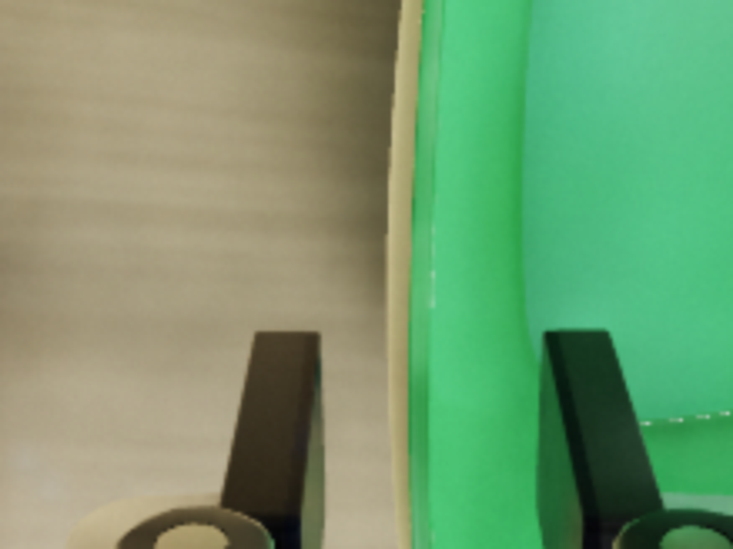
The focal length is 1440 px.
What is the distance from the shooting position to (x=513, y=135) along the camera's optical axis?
0.719 feet

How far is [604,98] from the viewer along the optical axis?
22.3cm

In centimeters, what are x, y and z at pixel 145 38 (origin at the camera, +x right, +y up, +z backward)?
(-3.1, 3.3, -20.3)

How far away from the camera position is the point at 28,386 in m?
0.216

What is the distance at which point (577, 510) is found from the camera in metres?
0.115

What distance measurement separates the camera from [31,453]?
0.722 ft

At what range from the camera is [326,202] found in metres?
0.221

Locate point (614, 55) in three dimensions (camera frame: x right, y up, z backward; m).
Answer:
(0.038, 0.034, -0.221)

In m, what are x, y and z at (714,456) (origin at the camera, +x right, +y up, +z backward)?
(0.061, -0.032, -0.250)

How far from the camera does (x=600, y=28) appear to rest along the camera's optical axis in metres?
0.219

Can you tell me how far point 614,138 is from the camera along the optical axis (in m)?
0.226

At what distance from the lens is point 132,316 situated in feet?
0.713
